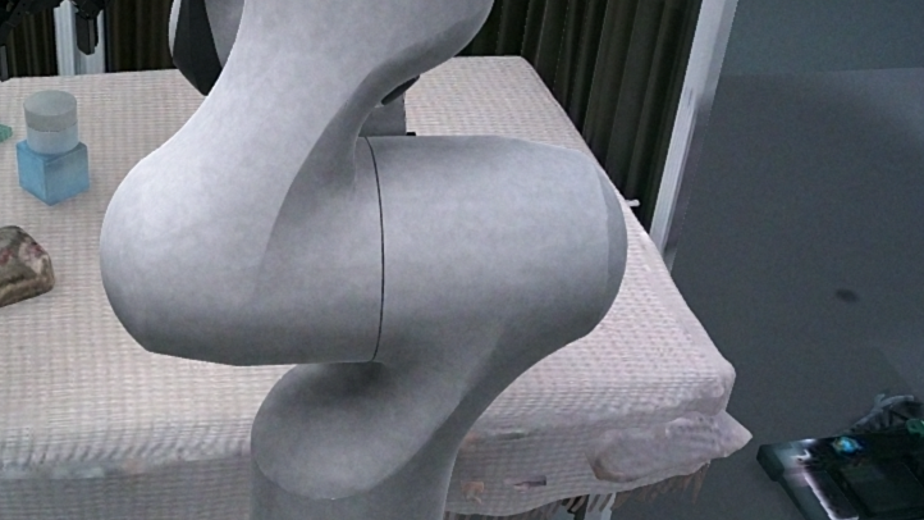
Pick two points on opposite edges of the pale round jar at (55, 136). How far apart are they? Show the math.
True size ≈ 5.0 cm
Edges: (27, 139), (79, 135)
Apparent size = √((79 − 27)² + (139 − 135)²) = 52 px
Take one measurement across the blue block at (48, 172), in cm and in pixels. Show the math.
True size ≈ 7.0 cm
Edges: (18, 174), (88, 170)
Apparent size = √((88 − 18)² + (174 − 170)²) = 70 px
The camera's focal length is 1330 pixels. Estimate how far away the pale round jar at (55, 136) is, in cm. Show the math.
Depth = focal length × true size ÷ apparent size = 1330 × 5.0 ÷ 52 = 127.9 cm
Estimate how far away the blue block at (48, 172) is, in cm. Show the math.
Depth = focal length × true size ÷ apparent size = 1330 × 7.0 ÷ 70 = 133.0 cm
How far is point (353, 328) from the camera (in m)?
0.613
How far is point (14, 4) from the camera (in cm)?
119.0
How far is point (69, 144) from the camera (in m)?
1.288
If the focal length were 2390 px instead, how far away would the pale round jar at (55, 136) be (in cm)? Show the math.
Depth = focal length × true size ÷ apparent size = 2390 × 5.0 ÷ 52 = 229.8 cm
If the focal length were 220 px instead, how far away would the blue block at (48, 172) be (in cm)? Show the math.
Depth = focal length × true size ÷ apparent size = 220 × 7.0 ÷ 70 = 22.0 cm
